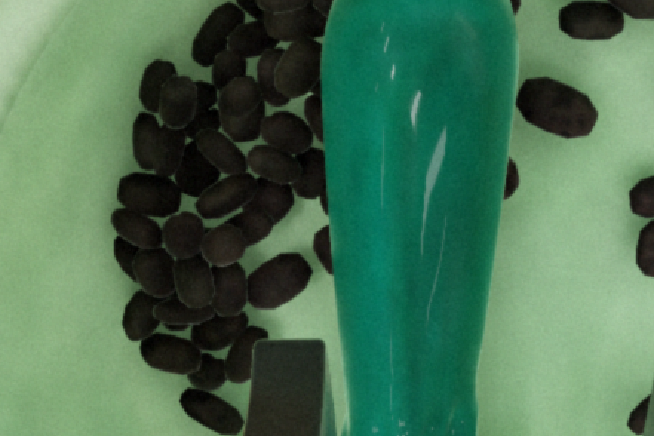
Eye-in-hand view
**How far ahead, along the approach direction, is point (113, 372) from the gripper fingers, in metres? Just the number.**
0.041

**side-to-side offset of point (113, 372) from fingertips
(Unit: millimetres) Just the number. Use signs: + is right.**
-57

